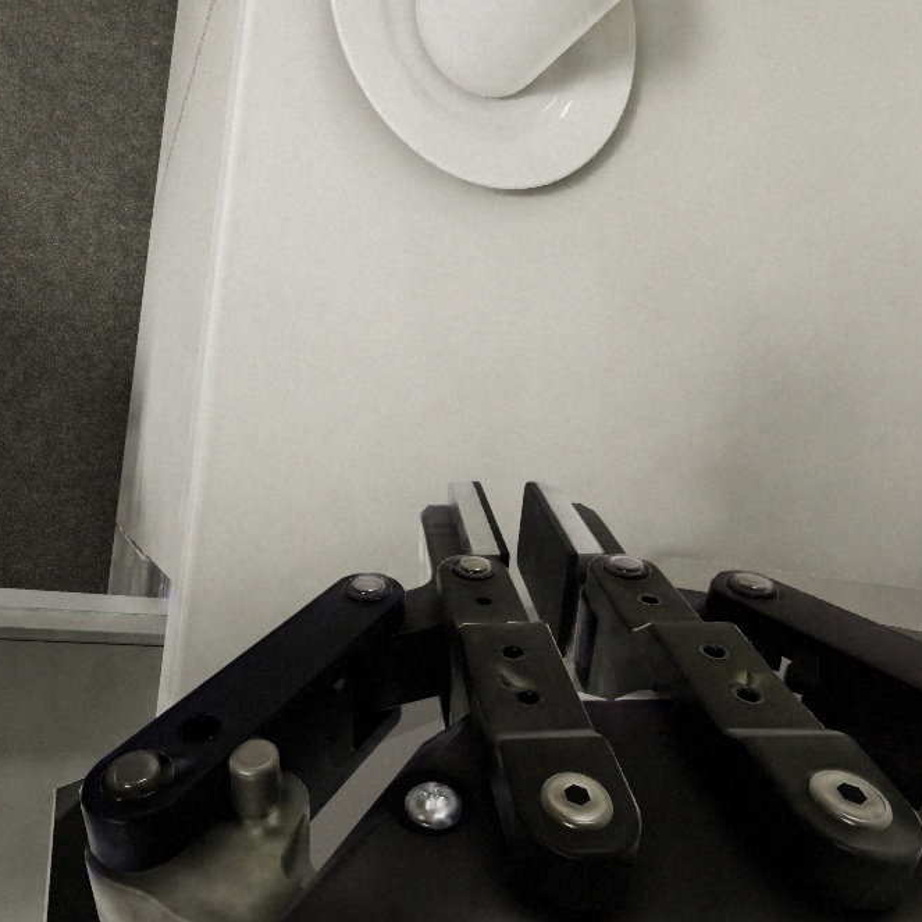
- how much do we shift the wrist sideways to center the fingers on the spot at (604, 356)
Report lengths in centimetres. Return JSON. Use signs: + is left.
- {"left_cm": -12}
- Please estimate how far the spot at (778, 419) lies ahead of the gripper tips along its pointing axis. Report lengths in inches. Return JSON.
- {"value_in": 13}
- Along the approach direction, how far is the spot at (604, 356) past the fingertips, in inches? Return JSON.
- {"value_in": 12}
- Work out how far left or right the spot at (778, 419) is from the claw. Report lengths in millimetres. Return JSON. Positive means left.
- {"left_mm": -261}
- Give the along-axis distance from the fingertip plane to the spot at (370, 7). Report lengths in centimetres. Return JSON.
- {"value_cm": 30}
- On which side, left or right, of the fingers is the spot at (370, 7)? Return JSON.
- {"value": "left"}
